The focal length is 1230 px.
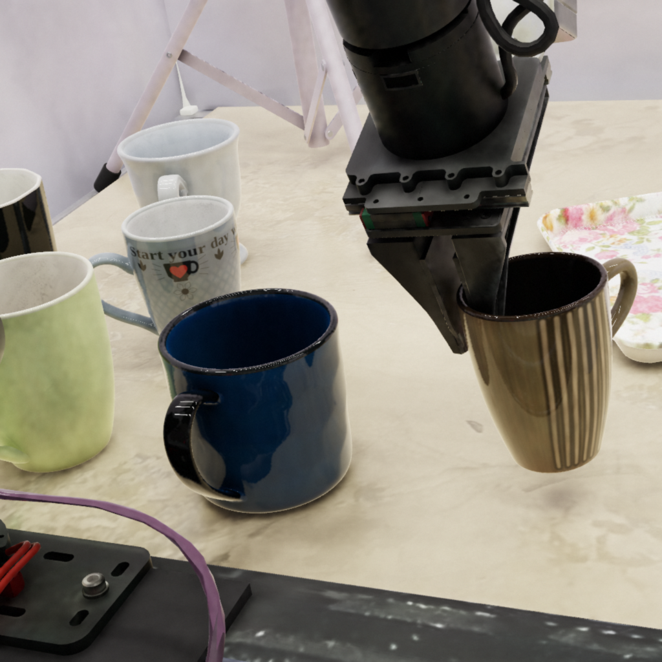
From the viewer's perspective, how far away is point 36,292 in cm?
69.5

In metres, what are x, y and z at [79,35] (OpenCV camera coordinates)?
(-0.237, -0.278, 1.159)

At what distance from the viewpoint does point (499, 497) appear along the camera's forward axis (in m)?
0.597

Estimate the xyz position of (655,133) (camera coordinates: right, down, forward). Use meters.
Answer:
(0.272, -0.165, 1.027)

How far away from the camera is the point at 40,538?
0.591 metres

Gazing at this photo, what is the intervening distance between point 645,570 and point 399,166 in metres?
0.205

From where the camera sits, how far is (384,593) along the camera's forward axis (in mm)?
537

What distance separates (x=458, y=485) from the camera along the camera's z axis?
2.003ft

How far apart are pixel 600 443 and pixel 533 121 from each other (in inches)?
5.90

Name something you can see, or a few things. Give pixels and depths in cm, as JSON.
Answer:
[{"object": "tripod", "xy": [303, 57], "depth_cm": 102.4}, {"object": "grey blue patterned mug", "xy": [201, 260], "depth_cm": 72.7}]

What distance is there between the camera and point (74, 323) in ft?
2.083

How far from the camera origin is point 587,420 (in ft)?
1.785

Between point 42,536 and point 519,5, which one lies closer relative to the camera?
point 519,5

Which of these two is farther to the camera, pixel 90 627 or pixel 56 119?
pixel 56 119

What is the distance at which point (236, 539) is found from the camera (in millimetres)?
596

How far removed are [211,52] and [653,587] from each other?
91.3 cm

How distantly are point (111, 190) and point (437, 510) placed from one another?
1.932 ft
